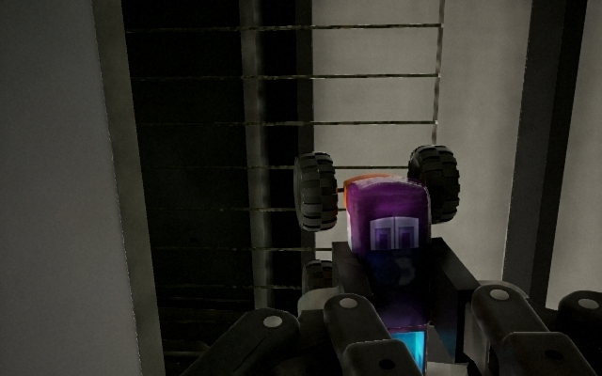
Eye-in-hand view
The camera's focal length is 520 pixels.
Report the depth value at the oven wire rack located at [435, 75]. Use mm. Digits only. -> 261
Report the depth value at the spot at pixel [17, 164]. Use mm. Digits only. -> 162
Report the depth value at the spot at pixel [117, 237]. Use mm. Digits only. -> 166
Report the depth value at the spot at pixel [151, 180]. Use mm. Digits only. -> 357
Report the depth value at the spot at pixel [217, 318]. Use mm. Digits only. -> 365
